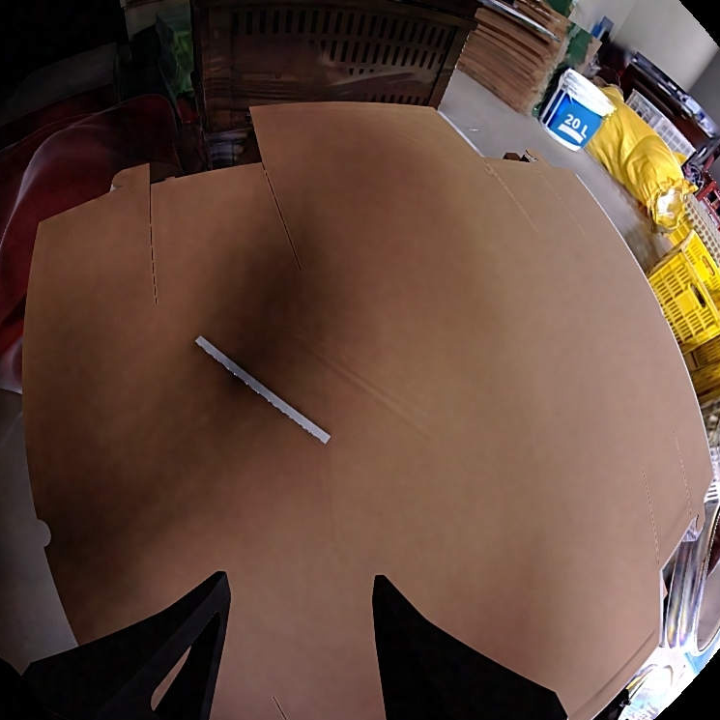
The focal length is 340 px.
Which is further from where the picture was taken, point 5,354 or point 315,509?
point 5,354

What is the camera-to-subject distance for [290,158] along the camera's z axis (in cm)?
32.5

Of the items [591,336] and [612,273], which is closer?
[591,336]

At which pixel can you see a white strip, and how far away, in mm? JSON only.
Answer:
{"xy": [255, 386], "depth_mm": 233}

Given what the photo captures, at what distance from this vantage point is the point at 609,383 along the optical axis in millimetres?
329

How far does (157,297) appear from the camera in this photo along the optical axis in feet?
0.780

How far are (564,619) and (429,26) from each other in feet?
2.673

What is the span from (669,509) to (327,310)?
0.507 m

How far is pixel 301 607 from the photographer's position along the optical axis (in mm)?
189

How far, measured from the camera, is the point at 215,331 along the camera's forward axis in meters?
0.241

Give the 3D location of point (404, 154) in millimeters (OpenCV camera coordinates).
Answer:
(61, -255, 374)

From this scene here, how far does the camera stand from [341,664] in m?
0.179

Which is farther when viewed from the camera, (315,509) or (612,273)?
(612,273)

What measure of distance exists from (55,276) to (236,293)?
18.2 centimetres

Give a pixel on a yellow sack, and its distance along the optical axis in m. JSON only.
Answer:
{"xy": [658, 178], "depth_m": 1.048}

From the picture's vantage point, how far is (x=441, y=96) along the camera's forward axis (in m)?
0.529

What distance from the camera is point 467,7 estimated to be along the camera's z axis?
316 mm

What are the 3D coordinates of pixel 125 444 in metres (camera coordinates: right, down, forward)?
(-0.162, 0.061, 0.196)

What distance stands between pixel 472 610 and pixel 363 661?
0.301 ft
